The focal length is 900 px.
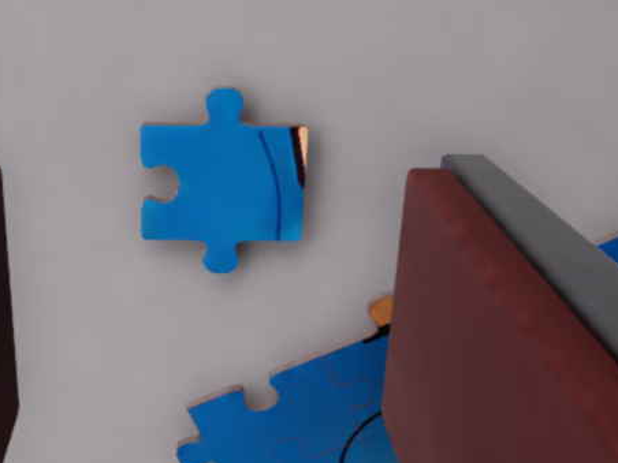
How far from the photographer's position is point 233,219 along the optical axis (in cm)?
11.3

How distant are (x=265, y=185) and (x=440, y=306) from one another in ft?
0.168

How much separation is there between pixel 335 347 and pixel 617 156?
0.140 ft

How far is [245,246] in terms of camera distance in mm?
117

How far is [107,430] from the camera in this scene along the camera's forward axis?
125mm

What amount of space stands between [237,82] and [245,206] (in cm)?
1.5

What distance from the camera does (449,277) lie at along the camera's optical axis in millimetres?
62

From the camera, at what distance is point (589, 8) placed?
4.35 inches

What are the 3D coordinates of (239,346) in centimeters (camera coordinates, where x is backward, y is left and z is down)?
(-12.2, 1.0, 1.6)

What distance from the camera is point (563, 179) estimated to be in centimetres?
11.8

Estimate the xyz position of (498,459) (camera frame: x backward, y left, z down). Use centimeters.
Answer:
(-5.2, -1.0, 1.3)

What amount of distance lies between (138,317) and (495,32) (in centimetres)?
5.7

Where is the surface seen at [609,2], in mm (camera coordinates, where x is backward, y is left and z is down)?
(-111, -34, -27)

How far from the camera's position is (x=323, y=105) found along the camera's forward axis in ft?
0.364

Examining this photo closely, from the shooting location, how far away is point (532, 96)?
0.114 m

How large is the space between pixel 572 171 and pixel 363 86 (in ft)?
0.095

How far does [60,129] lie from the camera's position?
4.24 inches
